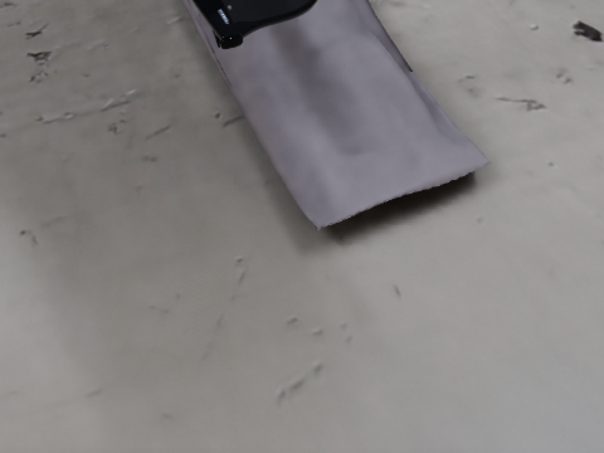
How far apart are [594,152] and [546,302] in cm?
8.0

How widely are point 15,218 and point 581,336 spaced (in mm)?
234

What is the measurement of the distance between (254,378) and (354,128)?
118 mm

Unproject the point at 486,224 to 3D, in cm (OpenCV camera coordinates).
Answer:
(7.6, -0.1, 63.6)

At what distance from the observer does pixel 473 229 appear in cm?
63.4

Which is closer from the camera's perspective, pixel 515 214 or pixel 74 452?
pixel 74 452

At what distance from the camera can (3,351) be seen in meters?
0.601

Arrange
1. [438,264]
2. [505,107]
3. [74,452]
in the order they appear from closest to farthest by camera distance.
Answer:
1. [74,452]
2. [438,264]
3. [505,107]

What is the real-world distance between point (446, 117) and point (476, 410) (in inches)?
5.31

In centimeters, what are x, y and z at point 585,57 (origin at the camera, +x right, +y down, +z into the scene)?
(12.6, -7.5, 68.7)

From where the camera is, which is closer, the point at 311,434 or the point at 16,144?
the point at 311,434

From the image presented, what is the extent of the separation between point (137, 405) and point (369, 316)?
9.7 centimetres

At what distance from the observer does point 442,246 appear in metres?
0.630

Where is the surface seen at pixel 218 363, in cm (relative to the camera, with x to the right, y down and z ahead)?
(-3.2, 5.3, 59.9)

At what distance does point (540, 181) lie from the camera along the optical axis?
0.648m

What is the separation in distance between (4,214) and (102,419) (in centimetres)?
10.6

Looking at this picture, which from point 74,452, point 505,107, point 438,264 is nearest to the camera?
point 74,452

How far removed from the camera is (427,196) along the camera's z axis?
2.112ft

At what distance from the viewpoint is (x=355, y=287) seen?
0.618 metres

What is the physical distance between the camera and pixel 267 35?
66.3cm

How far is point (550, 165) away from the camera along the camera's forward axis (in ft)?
2.143

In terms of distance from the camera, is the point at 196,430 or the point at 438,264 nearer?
the point at 196,430

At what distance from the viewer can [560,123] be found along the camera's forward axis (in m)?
0.666
